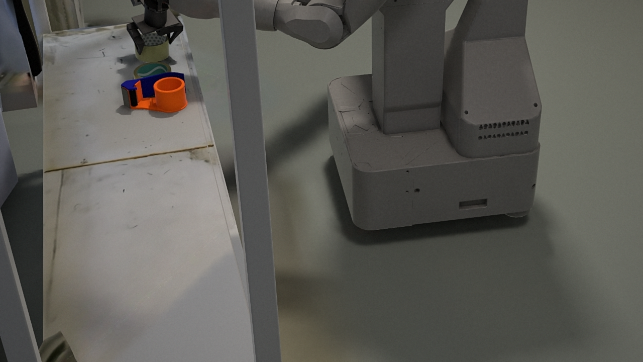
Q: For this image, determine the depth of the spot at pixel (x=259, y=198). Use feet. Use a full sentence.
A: Along the camera's viewing axis, the spot at pixel (x=259, y=198) is 4.5 feet out.
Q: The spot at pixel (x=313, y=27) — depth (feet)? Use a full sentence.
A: In this image, the depth of the spot at pixel (x=313, y=27) is roughly 7.7 feet.
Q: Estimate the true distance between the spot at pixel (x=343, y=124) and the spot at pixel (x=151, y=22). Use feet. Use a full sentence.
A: The vector from the spot at pixel (x=343, y=124) to the spot at pixel (x=151, y=22) has a length of 1.9 feet.
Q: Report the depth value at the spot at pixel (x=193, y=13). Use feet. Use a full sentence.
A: Measured from the camera, the spot at pixel (x=193, y=13) is 8.0 feet away.
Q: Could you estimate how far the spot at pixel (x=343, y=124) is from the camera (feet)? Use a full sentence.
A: The range from the camera to the spot at pixel (x=343, y=124) is 9.0 feet.
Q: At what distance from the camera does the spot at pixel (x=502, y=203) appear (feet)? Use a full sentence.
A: The distance from the camera to the spot at pixel (x=502, y=203) is 8.7 feet.
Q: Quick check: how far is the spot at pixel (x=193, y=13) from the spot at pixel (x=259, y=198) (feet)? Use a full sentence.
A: The distance from the spot at pixel (x=193, y=13) to the spot at pixel (x=259, y=198) is 3.9 feet.
